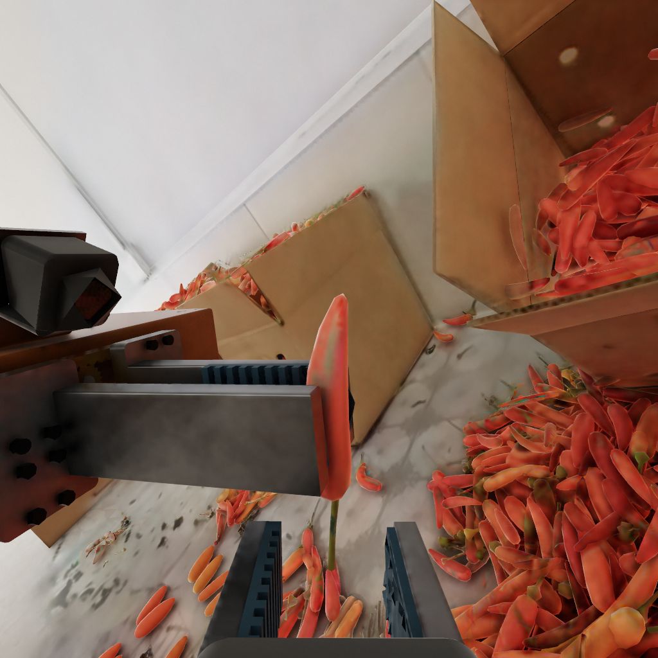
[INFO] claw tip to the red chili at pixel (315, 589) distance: 29.3 centimetres
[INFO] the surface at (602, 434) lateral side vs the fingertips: right
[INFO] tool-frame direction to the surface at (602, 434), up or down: down
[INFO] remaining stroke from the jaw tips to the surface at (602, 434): 15.8 centimetres
